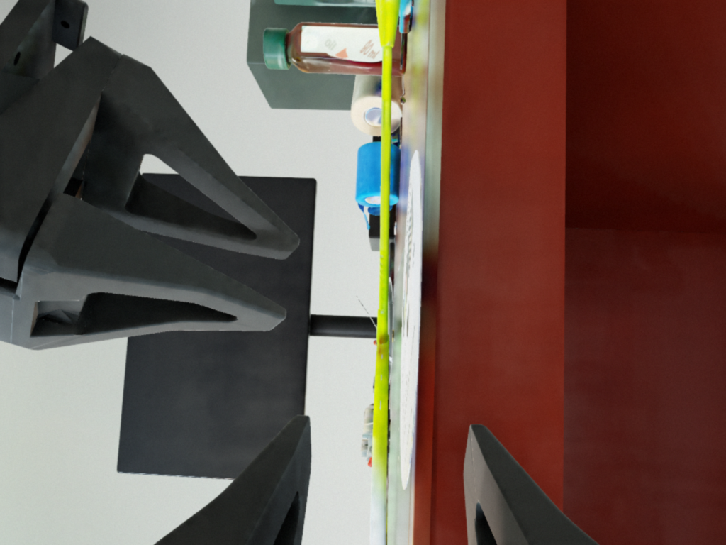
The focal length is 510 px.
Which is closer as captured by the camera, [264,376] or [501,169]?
[501,169]

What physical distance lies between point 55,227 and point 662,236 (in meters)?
1.007

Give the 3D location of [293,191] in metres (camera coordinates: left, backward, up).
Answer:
(0.111, -0.827, 0.130)

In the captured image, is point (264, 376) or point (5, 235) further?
point (264, 376)

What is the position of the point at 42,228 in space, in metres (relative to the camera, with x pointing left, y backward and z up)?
(0.073, -0.117, 0.010)

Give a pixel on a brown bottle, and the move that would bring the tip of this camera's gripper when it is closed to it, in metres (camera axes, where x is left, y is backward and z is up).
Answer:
(304, 52), offset (0.058, -0.358, 0.236)

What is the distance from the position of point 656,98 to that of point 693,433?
28.57 inches

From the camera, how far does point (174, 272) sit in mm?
142

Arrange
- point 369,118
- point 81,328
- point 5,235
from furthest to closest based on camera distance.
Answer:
point 369,118 → point 81,328 → point 5,235

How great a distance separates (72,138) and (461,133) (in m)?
0.113

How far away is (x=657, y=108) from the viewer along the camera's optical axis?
0.419m

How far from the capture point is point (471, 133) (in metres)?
0.167

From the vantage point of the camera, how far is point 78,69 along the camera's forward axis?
142mm

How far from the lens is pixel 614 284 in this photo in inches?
36.04

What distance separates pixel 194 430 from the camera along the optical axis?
799 mm

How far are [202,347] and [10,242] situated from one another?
729 millimetres

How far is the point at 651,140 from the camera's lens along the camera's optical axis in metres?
0.489

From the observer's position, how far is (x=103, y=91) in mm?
140

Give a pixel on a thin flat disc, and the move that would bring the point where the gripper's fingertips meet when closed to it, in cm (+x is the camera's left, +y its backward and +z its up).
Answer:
(410, 398), offset (-0.8, -3.9, 0.0)
